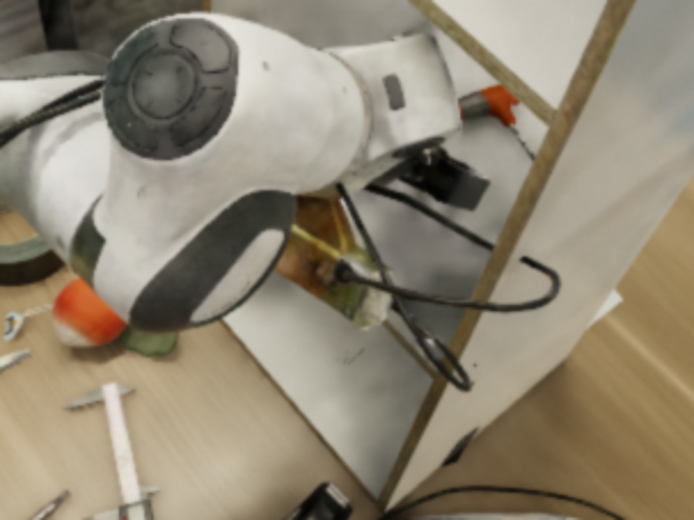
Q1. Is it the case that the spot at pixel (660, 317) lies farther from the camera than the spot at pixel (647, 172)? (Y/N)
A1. Y

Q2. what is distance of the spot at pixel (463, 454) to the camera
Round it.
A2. 101 cm

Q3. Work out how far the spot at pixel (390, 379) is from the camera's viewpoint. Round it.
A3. 103 cm

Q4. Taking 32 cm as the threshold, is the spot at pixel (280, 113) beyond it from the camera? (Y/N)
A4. Y

